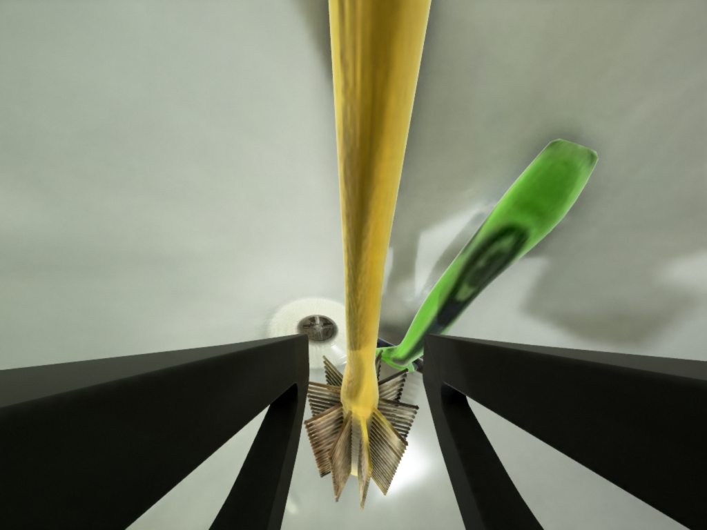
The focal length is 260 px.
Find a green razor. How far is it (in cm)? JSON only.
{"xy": [467, 280], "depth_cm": 7.3}
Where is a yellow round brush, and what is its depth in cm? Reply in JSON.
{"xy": [382, 64], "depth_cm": 2.9}
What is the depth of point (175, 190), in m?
0.07
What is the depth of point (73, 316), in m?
0.08
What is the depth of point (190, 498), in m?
0.16
